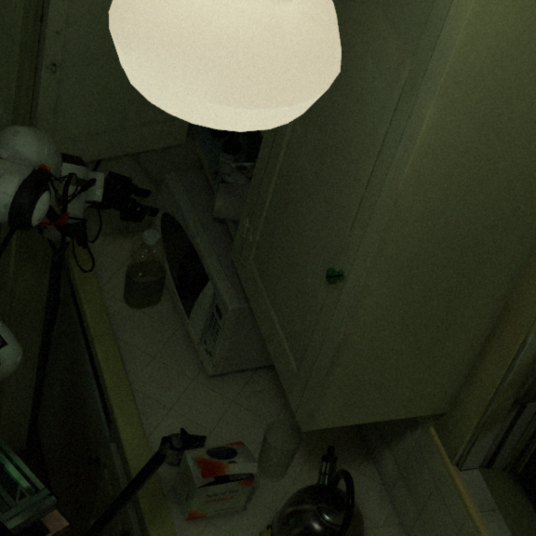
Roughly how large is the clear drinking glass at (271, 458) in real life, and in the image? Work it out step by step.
Real size ≈ 14.8 cm
Opposite edges: (262, 479), (290, 421)
Size in pixels = √((290 - 262)² + (479 - 421)²) = 64 px
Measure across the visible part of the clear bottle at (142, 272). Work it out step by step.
Real size ≈ 9.5 cm
Opposite edges: (126, 271), (165, 275)
Size in pixels = √((165 - 126)² + (275 - 271)²) = 39 px
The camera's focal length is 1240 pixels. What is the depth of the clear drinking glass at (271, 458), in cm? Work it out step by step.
Depth = focal length · real size / size in pixels = 1240 · 14.8 / 64 = 286.8 cm
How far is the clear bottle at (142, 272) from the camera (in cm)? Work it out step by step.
Depth = focal length · real size / size in pixels = 1240 · 9.5 / 39 = 302.1 cm
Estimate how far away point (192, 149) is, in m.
3.085
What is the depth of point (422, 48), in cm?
189.5
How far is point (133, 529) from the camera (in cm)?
272.6
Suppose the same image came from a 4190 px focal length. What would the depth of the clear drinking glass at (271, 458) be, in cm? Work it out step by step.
Depth = focal length · real size / size in pixels = 4190 · 14.8 / 64 = 968.9 cm
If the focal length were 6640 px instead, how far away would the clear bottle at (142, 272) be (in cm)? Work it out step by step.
Depth = focal length · real size / size in pixels = 6640 · 9.5 / 39 = 1617.4 cm
